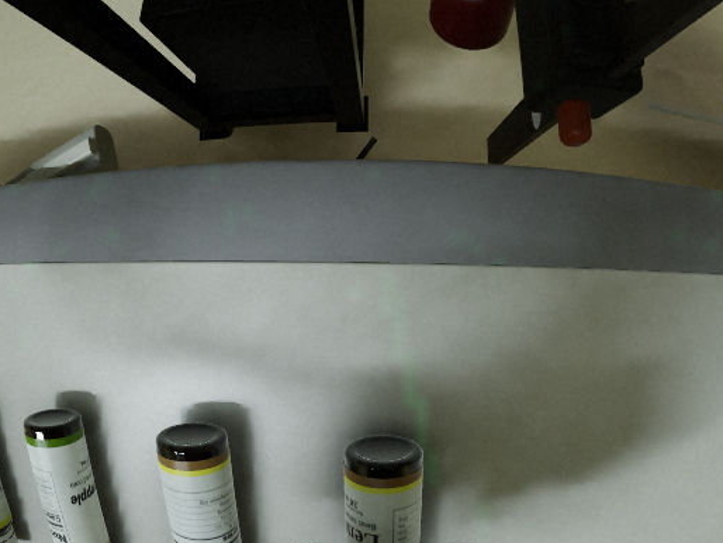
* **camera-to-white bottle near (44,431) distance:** 11.9 cm
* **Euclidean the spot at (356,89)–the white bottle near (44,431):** 55.2 cm
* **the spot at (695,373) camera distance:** 13.1 cm
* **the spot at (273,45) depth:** 51.8 cm
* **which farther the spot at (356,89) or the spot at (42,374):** the spot at (356,89)
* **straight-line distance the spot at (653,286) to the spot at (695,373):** 4.0 cm
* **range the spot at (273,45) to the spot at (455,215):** 48.8 cm
